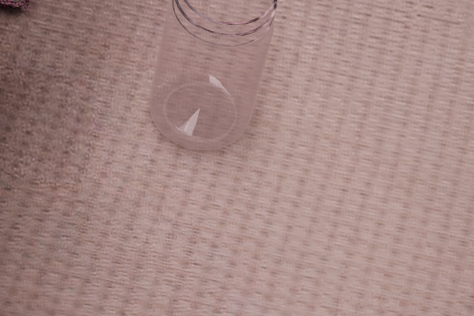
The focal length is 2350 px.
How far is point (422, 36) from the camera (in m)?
1.34
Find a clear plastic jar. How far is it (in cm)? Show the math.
Position in the image: (220, 90)
Opposite edges: (161, 38), (266, 59)
Size in pixels = sqrt((266 - 161)^2 + (59 - 38)^2) = 107 px
True size: about 5.6 cm
Depth = focal length * true size / size in pixels = 2350 * 5.6 / 107 = 123.0 cm
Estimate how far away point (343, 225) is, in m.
1.25
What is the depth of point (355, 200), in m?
1.26
